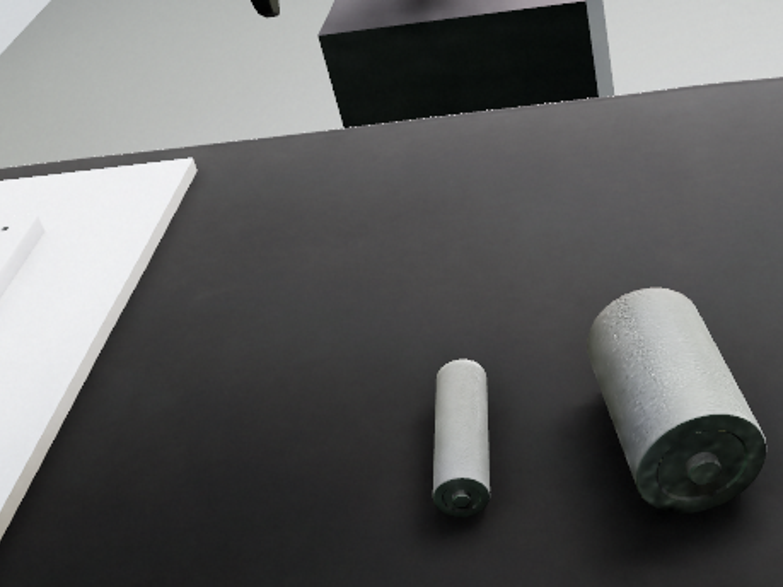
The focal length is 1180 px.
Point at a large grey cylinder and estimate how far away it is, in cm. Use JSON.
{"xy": [703, 446], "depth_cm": 29.4}
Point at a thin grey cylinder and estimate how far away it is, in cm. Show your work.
Position in the image: (469, 482)
Endpoints: (435, 438), (487, 438)
Size in pixels = 487 - 435 = 52 px
Physical size ≈ 1.5 cm
Depth = focal length · physical size / size in pixels = 1180 · 1.5 / 52 = 34.0 cm
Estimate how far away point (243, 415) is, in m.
0.371
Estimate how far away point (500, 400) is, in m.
0.356
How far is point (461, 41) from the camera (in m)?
0.608
